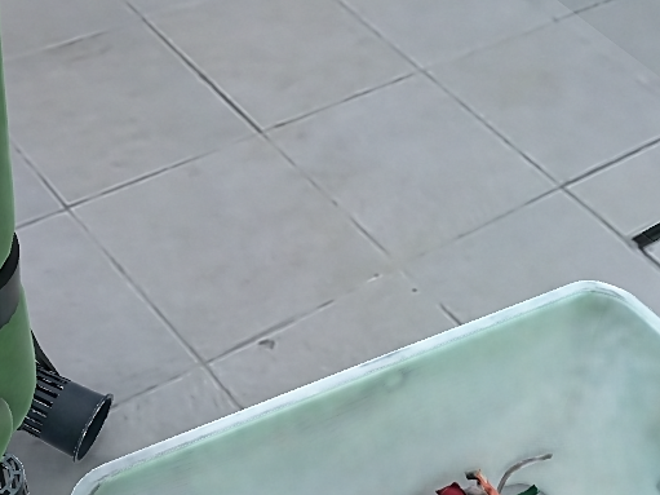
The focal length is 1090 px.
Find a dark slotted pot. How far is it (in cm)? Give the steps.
Position in the image: (69, 431)
Endpoints: (51, 445), (75, 382)
Apparent span = √((75 - 51)² + (445 - 382)²) = 67 px
Physical span ≈ 6.7 cm
Distance = focal length × physical span / apparent span = 1090 × 6.7 / 67 = 109.0 cm
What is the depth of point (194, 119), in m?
1.52
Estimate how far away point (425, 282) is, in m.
1.38
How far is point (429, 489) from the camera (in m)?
1.07
